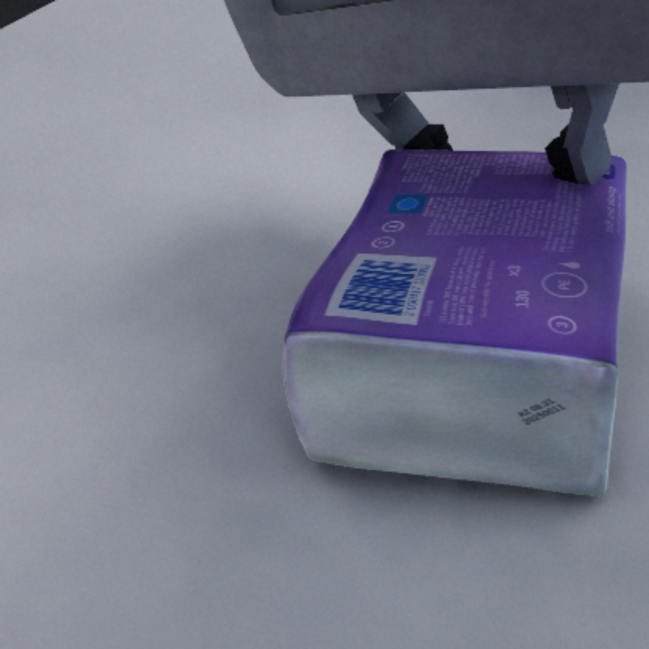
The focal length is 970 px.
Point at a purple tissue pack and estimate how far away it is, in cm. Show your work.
Pixel: (463, 333)
Opposite edges: (294, 308), (617, 326)
Size in pixels = sqrt((617 - 294)**2 + (326 - 308)**2) = 324 px
Real size ~ 10.3 cm
Depth = focal length * real size / size in pixels = 970 * 10.3 / 324 = 30.8 cm
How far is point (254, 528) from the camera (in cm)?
33.9
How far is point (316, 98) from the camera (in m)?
0.596
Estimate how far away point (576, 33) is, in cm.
30.8
